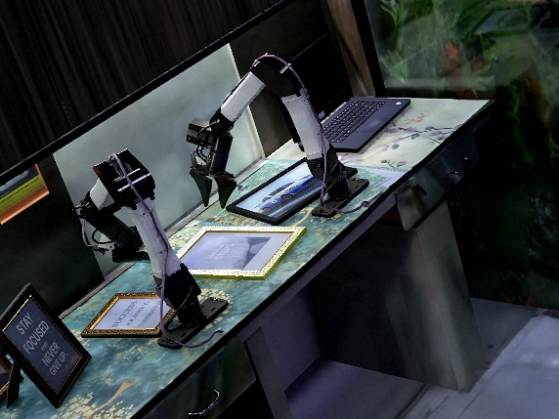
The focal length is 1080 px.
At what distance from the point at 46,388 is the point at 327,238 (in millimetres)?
828

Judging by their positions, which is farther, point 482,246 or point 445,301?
point 482,246

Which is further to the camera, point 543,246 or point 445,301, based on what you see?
point 543,246

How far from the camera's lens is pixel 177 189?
3.178m

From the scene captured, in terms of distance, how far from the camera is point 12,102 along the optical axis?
2.265 m

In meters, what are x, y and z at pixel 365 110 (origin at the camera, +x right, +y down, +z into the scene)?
(0.280, -0.320, 3.483)

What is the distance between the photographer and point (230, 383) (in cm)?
258.4

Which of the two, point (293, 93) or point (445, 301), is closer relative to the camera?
point (293, 93)

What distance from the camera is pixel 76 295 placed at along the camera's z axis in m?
2.926

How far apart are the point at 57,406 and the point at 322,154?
0.975 m

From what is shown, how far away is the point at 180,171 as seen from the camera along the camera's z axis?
318.0cm

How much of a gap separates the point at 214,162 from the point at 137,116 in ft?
0.831

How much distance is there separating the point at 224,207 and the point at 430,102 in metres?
0.825

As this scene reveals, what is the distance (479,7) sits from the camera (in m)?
3.262

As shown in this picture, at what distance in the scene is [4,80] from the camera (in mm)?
2246

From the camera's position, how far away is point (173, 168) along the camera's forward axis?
10.364 ft

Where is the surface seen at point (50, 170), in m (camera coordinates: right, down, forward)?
(-0.601, -0.103, 2.825)
